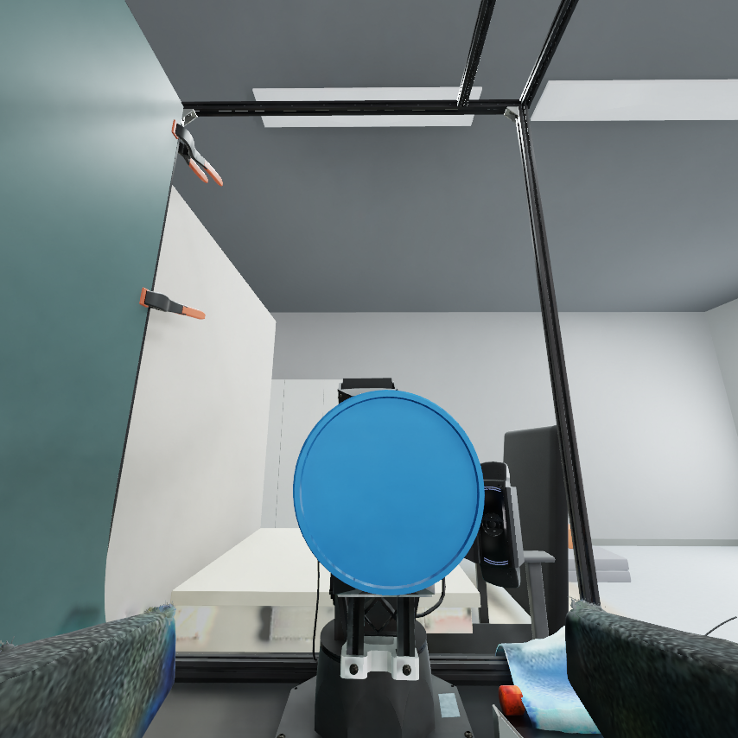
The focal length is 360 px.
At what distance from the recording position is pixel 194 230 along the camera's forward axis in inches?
37.02

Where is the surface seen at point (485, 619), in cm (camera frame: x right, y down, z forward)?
(40.9, 87.3, 134.8)

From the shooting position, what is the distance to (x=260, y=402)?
5.050 feet

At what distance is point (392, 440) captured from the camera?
0.113 metres

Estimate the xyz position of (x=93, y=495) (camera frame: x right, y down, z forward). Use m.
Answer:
(-0.398, 0.180, 0.540)

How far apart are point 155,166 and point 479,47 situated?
62.9 centimetres

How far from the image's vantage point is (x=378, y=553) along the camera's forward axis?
106mm

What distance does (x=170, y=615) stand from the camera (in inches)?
2.47

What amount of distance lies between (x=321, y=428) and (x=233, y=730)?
1.719ft

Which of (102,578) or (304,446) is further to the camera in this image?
(102,578)

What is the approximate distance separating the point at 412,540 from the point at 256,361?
1.445 meters

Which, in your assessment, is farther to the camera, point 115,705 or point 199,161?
point 199,161

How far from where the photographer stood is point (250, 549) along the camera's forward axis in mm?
1244

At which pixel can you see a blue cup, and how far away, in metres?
(380, 501), 0.109 metres

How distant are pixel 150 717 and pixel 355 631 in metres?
0.201

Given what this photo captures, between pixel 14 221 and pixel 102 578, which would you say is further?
pixel 102 578

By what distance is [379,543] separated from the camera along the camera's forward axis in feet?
0.349

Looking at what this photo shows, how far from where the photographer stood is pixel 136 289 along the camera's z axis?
2.011 ft
